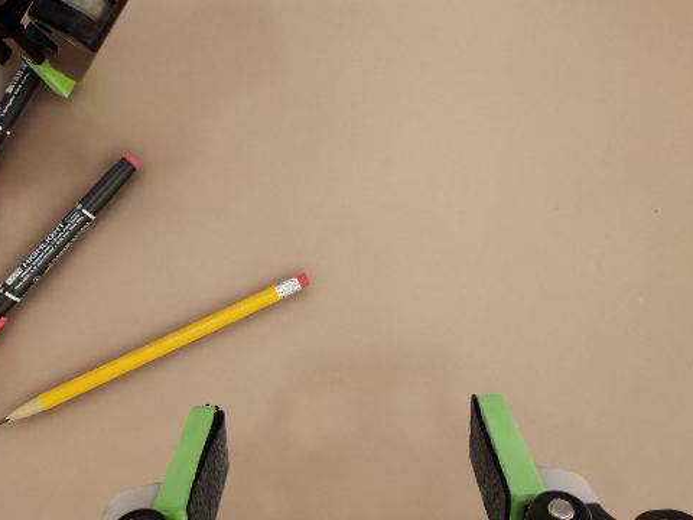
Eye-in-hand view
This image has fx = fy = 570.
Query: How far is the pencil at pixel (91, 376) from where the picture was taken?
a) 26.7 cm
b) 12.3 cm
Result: a
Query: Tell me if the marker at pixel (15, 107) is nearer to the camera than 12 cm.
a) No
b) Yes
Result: a
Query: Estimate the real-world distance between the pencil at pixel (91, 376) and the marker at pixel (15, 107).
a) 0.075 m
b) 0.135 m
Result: b
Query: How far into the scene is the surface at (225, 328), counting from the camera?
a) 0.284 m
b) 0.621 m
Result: a
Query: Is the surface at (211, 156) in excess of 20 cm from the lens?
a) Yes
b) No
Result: a
